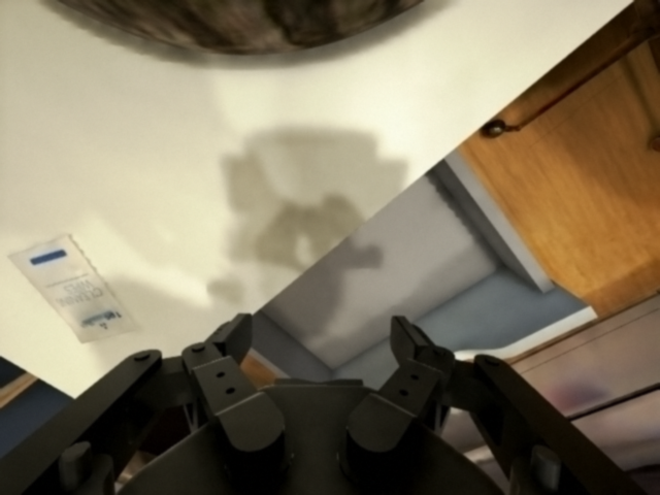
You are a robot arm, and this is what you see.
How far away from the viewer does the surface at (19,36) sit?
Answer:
0.11 meters
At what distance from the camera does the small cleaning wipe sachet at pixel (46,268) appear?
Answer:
0.16 meters
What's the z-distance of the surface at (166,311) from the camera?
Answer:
0.17 meters
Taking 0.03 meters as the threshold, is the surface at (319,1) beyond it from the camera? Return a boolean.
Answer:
true
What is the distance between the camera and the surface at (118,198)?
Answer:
0.14 meters
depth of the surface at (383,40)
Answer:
0.10 meters
